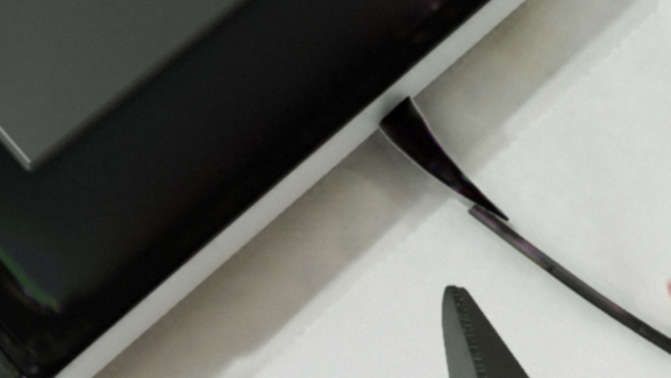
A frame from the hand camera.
how far forward along the gripper's pointing direction is the black power cord near x=413, y=129 relative to the finger tips
Answer:
I'd say 0.178 metres.
sideways move needed to align with the black power cord near x=413, y=129?
Answer:
0.064 metres to the right.
remaining gripper advance to the spot at pixel x=47, y=41?
Answer:
0.134 metres from the fingertips.
How far are the gripper fingertips from the spot at pixel x=258, y=155?
Answer:
The gap is 0.136 metres.
Say how far the tool tip is from the spot at pixel x=29, y=241.
Answer:
0.130 metres in a straight line.
